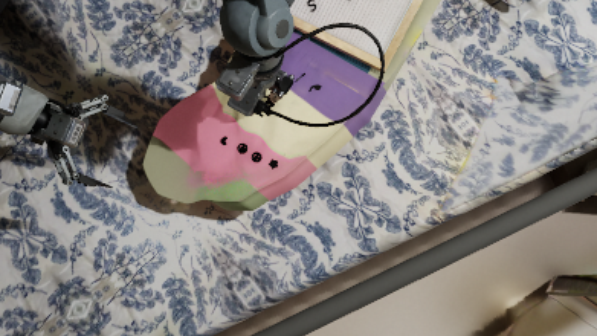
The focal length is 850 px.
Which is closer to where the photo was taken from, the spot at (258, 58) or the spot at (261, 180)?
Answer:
the spot at (258, 58)
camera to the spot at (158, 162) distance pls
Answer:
~151 cm
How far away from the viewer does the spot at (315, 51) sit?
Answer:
~149 cm
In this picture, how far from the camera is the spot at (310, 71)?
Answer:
~148 cm
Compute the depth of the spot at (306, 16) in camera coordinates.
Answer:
~149 cm
